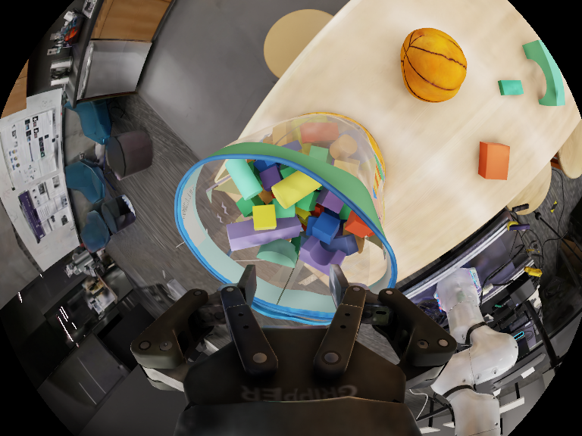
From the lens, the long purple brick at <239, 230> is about 36 cm away.
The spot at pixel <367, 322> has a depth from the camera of 11 cm.
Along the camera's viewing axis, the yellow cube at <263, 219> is 33 cm out.
